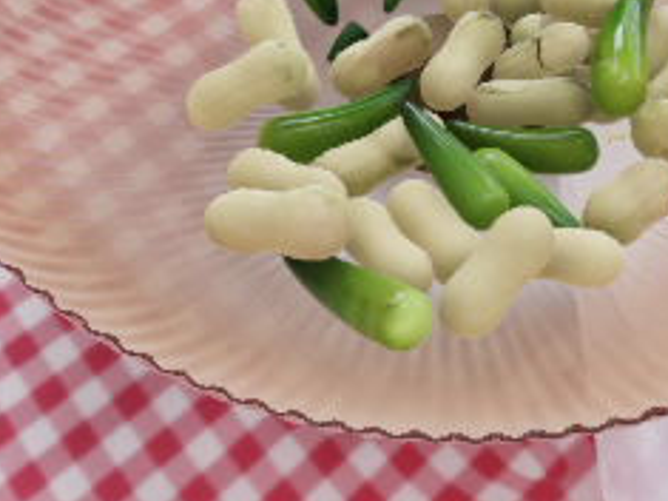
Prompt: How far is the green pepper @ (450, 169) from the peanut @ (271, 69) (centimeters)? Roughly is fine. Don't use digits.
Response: Six centimetres

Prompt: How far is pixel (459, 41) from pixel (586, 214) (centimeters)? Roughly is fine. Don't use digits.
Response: Seven centimetres

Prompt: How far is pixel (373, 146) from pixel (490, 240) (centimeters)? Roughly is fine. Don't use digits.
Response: Five centimetres

